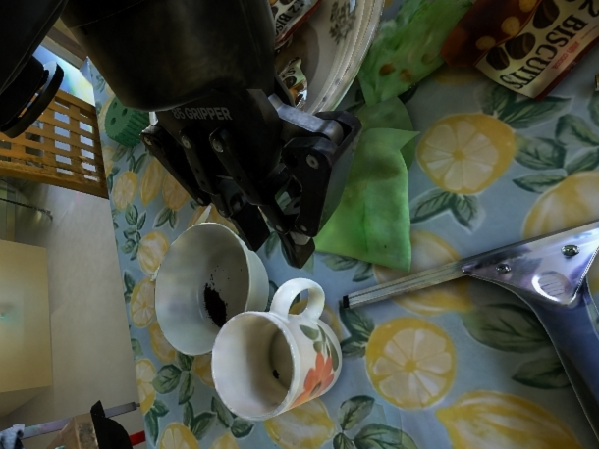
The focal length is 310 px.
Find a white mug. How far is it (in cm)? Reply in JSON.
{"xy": [277, 347], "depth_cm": 33.1}
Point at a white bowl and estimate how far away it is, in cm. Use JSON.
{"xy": [179, 293], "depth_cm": 39.4}
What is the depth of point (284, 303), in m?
0.250
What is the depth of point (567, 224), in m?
0.228
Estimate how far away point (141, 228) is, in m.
0.528
